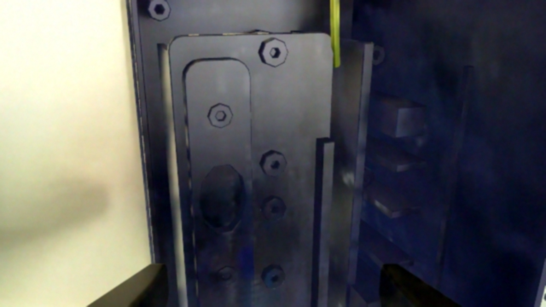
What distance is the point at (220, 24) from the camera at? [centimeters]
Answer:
14.2 cm
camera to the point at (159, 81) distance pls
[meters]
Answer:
0.141 m
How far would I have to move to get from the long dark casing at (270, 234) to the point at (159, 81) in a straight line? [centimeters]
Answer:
6.1 cm
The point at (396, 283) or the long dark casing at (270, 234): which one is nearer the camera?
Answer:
the point at (396, 283)
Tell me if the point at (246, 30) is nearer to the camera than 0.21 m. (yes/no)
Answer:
yes
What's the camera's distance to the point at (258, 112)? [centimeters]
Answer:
12.7 cm
